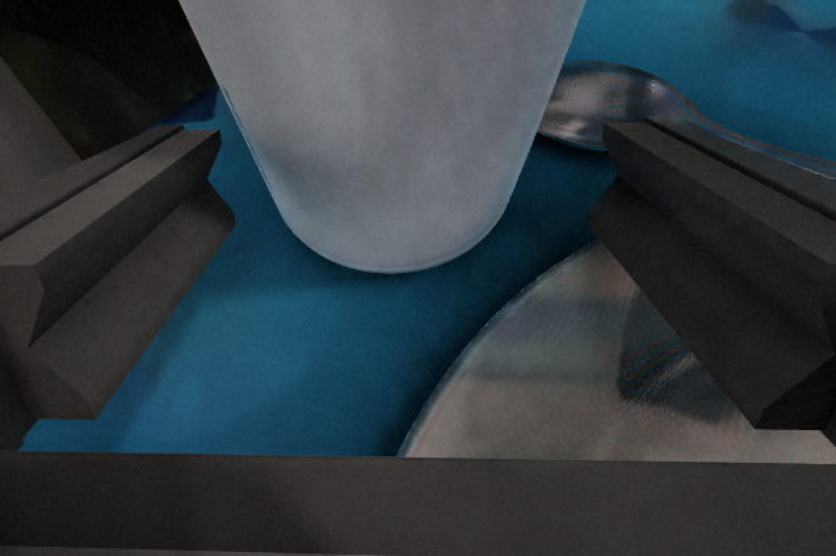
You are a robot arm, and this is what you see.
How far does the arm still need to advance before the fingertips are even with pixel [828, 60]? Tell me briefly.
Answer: Something like 3.2 inches.
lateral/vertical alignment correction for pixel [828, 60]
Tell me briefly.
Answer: About 5.8 inches right and 0.5 inches up.
